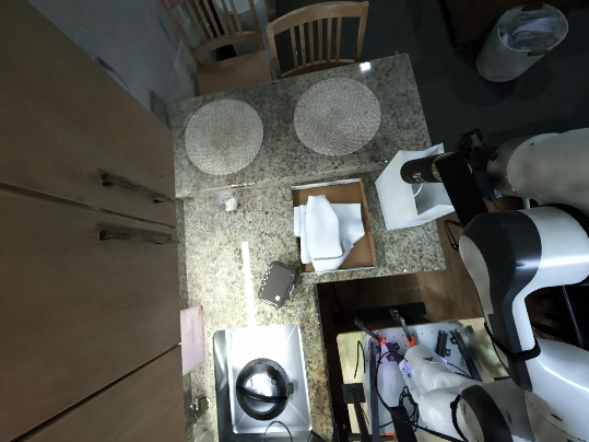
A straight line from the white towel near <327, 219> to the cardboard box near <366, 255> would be 24 cm long.
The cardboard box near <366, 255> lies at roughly 114 cm from the camera.
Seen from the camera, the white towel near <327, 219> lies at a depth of 111 cm.
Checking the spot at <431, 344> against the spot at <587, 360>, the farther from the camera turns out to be the spot at <431, 344>.
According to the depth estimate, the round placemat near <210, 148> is 116 cm from the camera.
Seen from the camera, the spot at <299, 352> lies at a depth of 125 cm.
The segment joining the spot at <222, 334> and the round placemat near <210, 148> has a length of 92 cm.
